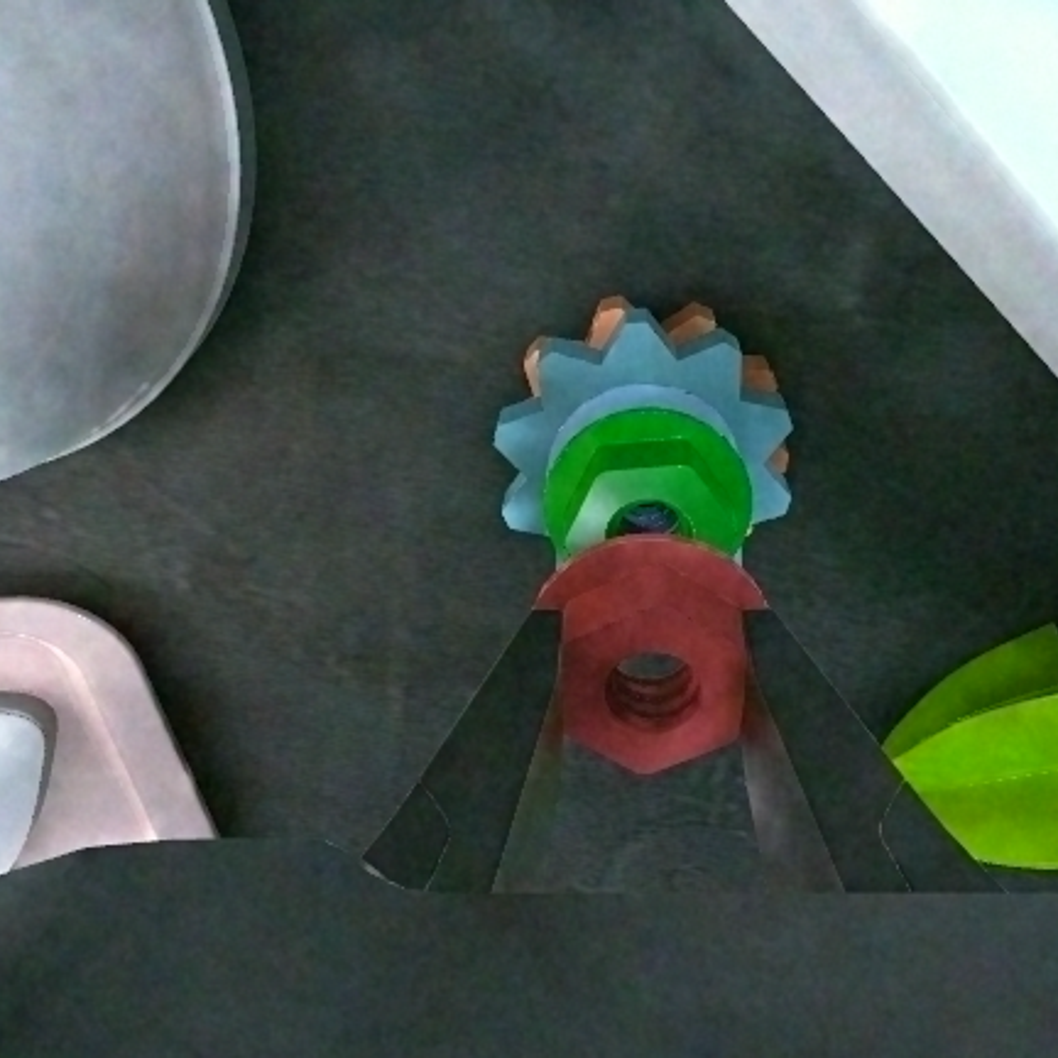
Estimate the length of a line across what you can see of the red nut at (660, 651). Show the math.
Real size ~ 3.1 cm
Opposite edges: (631, 534), (688, 759)
Apparent size = sqrt((688 - 631)**2 + (759 - 534)**2) = 232 px
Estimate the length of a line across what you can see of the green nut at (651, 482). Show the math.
Real size ~ 3.2 cm
Opposite edges: (546, 484), (748, 481)
Apparent size = sqrt((748 - 546)**2 + (484 - 481)**2) = 202 px
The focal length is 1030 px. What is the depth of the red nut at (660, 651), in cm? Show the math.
Distance = focal length * real size / apparent size = 1030 * 3.1 / 232 = 13.8 cm
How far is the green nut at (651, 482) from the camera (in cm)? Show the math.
Distance = focal length * real size / apparent size = 1030 * 3.2 / 202 = 16.3 cm
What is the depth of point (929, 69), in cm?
6.2
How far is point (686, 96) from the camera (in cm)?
16.9
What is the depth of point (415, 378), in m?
0.192
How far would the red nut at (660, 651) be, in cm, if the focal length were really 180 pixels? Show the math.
Distance = focal length * real size / apparent size = 180 * 3.1 / 232 = 2.4 cm
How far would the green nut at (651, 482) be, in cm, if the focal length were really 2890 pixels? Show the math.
Distance = focal length * real size / apparent size = 2890 * 3.2 / 202 = 45.8 cm
